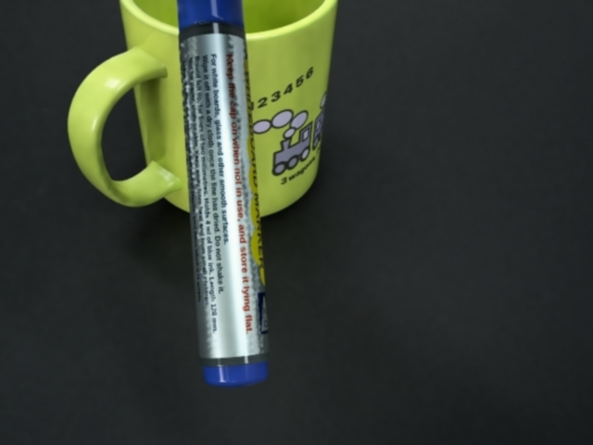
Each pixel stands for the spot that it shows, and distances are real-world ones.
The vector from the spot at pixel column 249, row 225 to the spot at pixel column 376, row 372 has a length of 11.4 centimetres.
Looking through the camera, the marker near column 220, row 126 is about 17.7 centimetres away.
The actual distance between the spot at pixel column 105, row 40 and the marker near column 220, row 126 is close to 26.2 centimetres.
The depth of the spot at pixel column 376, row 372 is 26.7 centimetres.
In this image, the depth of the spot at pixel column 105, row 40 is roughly 40.8 centimetres.
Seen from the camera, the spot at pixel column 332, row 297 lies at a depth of 29.0 centimetres.
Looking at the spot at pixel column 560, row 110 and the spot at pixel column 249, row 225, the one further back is the spot at pixel column 560, row 110.
